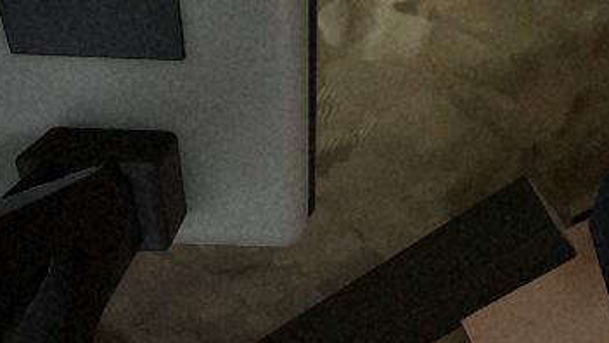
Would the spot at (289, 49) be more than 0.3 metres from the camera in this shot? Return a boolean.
True

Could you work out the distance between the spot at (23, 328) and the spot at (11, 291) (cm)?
Around 37.7 centimetres

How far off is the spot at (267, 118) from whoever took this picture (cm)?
Around 63.5 centimetres

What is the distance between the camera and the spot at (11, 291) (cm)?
Around 41.0 centimetres

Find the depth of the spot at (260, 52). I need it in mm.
Around 594 millimetres

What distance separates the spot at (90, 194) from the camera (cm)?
Around 8.9 centimetres

